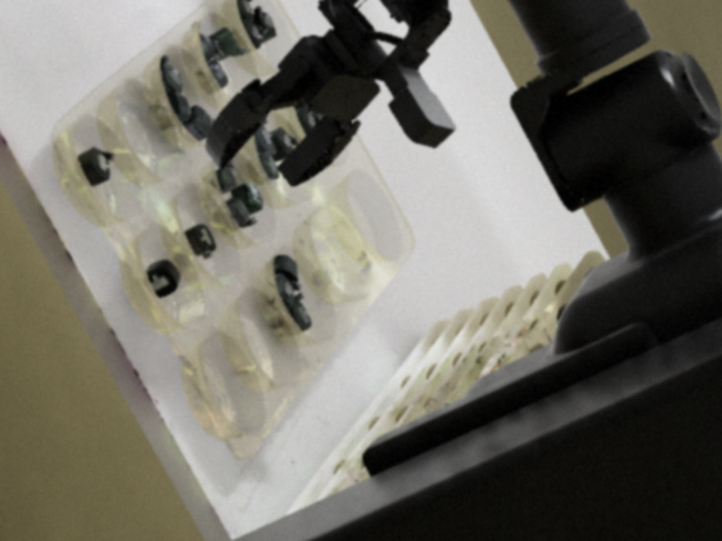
Q1. What's the distance from my viewpoint to the surface at (586, 87), in m? Return JSON.
A1. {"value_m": 2.68}

Q2. What's the distance from my viewpoint to the surface at (432, 384), in m? Return JSON.
A2. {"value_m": 3.30}

Q3. What's the distance from my viewpoint to the surface at (42, 347), in m? Return JSON.
A3. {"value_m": 4.55}

Q4. What's the distance from my viewpoint to the surface at (615, 288), in m? Return JSON.
A4. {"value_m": 2.63}

Q5. What's the distance from my viewpoint to the surface at (702, 89), in m? Return JSON.
A5. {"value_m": 2.67}

